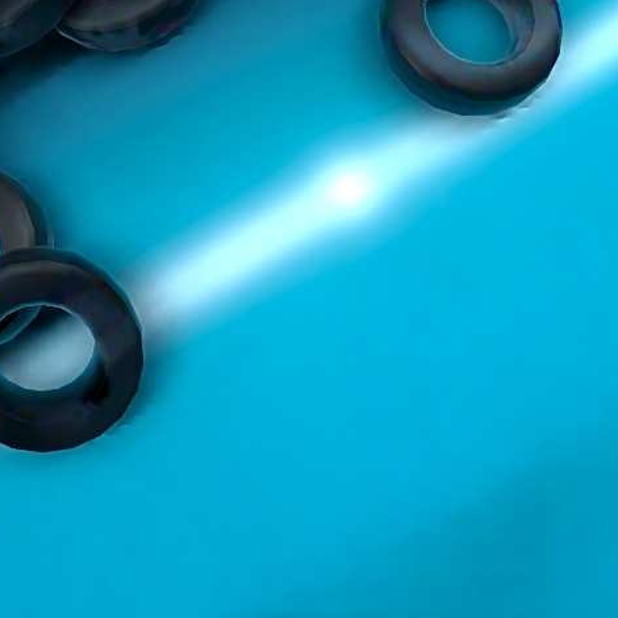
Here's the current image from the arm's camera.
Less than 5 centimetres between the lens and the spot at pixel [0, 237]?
No

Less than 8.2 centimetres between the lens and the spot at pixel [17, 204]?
No

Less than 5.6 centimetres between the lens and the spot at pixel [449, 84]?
No

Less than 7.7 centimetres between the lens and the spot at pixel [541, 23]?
No

